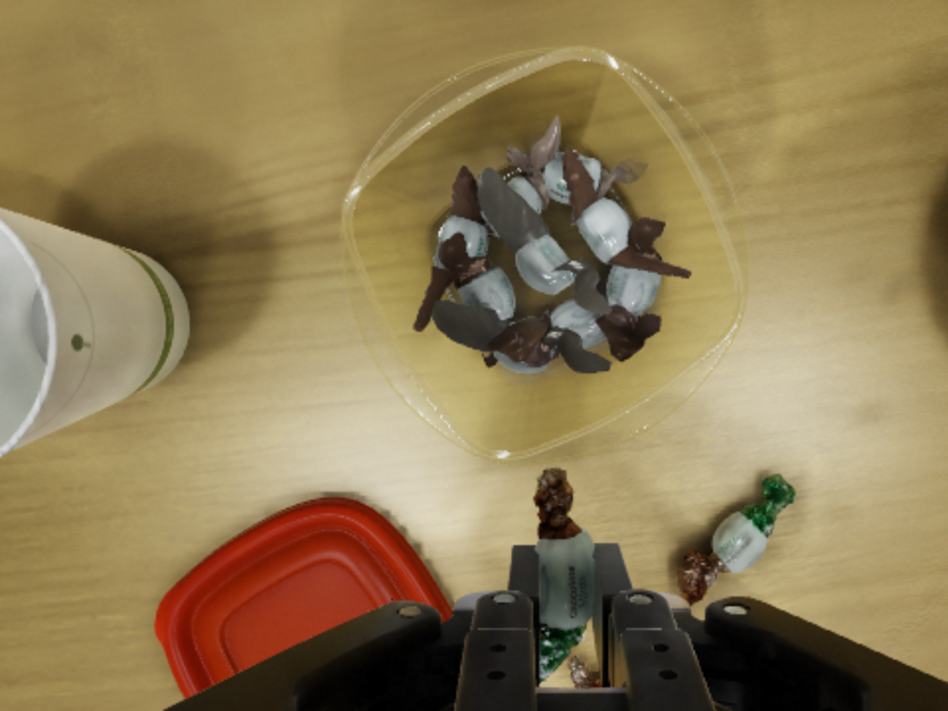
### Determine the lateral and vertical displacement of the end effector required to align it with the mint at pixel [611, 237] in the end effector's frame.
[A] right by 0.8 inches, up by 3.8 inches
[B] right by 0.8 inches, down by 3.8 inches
[A]

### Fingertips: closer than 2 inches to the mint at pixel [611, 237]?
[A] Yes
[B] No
[B]

